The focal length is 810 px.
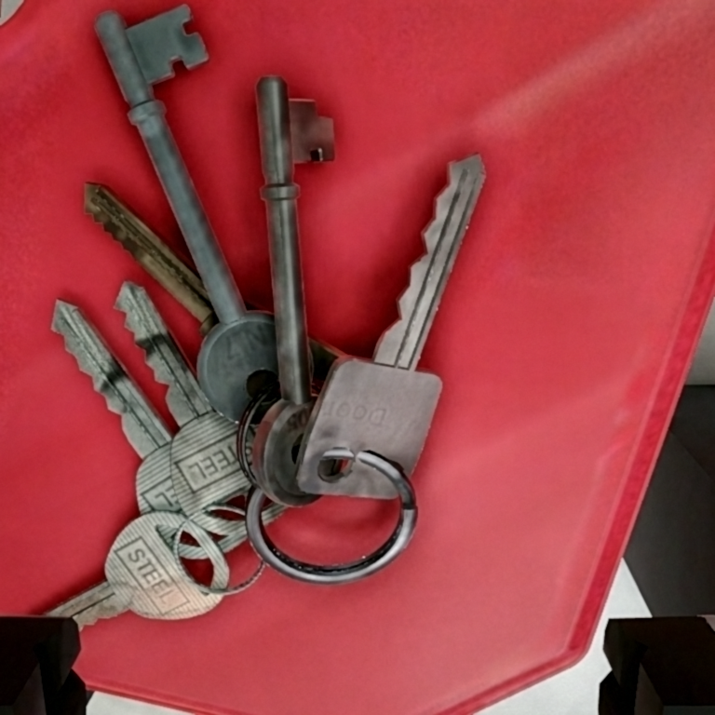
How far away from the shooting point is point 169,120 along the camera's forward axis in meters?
0.135

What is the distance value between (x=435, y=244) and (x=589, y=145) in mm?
31

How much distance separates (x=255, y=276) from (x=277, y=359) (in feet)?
0.054

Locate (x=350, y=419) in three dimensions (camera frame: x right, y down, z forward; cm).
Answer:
(-0.1, 1.0, 13.1)

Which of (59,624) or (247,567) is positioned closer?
(59,624)

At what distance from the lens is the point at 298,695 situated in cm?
16.3

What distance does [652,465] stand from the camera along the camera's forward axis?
0.484 feet

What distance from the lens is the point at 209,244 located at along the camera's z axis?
13.0 centimetres

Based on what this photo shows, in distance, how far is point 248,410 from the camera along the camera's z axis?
0.132 m

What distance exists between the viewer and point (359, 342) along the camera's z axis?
143 mm

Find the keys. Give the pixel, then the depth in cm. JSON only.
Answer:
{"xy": [354, 419], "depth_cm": 13.1}

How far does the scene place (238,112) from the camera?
0.438ft

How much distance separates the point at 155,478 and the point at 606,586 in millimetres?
88

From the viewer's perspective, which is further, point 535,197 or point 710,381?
point 710,381

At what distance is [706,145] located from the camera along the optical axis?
0.130m

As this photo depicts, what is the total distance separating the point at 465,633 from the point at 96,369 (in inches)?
3.38

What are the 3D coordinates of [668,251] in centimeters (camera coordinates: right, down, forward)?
(5.2, -1.8, 13.5)

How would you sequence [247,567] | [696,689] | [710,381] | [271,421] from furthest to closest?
[710,381]
[247,567]
[271,421]
[696,689]
